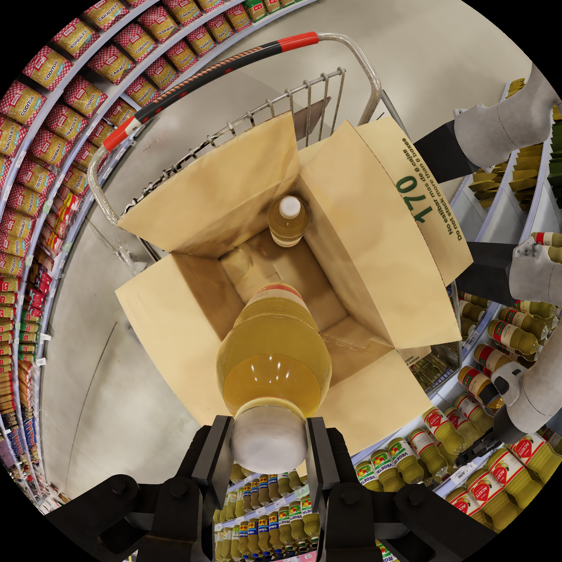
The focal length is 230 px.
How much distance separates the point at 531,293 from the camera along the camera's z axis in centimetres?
35.7

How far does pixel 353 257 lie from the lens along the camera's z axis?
323mm

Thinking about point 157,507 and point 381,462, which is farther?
point 381,462

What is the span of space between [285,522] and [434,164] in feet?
4.99

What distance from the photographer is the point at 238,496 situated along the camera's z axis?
1.02 metres

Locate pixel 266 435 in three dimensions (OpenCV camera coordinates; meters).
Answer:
(-0.005, 0.055, 0.069)

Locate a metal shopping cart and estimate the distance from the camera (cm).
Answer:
(308, 116), 38.2 cm

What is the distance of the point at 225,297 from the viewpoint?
1.583 feet

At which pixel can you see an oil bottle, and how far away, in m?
[437,427], 0.560 m

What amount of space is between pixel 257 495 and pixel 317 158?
1.60 m

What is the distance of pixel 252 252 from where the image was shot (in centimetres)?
59.8

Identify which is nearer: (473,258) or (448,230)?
(448,230)

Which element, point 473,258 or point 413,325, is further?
point 473,258

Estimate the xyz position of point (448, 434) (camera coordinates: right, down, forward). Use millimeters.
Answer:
(567, 518, 508)

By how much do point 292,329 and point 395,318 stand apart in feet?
0.81

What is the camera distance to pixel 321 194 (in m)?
0.31

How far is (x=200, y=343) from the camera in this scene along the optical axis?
1.079 ft

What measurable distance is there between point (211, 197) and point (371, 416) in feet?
1.26

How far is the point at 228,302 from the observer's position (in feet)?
1.59
